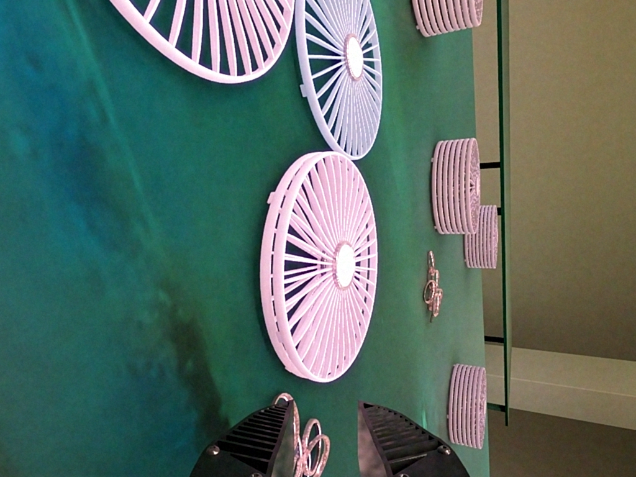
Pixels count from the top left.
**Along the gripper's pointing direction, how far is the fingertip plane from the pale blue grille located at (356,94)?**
Around 13.6 cm.

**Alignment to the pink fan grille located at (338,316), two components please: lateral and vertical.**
0.9 cm to the right; 3.1 cm up.

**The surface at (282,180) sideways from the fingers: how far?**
2.2 cm to the left.

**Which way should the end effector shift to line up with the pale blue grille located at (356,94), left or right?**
Right.

